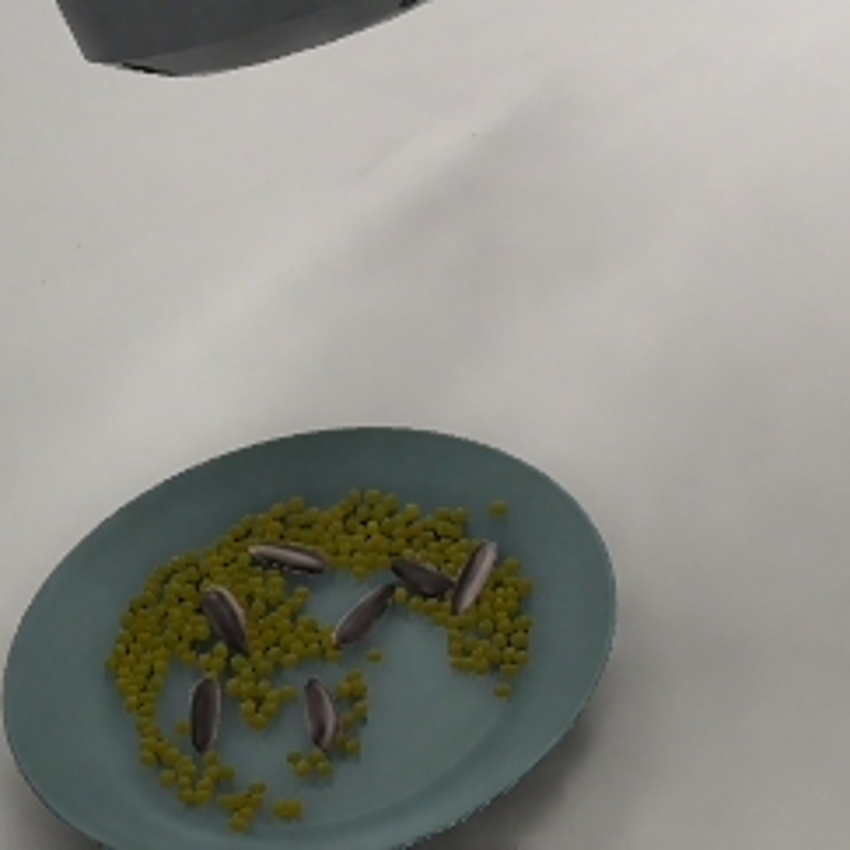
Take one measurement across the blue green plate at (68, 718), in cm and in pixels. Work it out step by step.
Real span: about 18.2 cm
Opposite edges: (14, 638), (611, 638)
Apparent span = 611 - 14 = 597 px
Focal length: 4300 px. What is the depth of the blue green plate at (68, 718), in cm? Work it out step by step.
Distance = focal length * real span / apparent span = 4300 * 18.2 / 597 = 131.1 cm
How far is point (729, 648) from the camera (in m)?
1.284
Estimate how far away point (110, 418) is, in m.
1.397
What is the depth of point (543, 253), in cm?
144.0
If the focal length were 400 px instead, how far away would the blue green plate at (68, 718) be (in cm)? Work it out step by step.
Distance = focal length * real span / apparent span = 400 * 18.2 / 597 = 12.2 cm
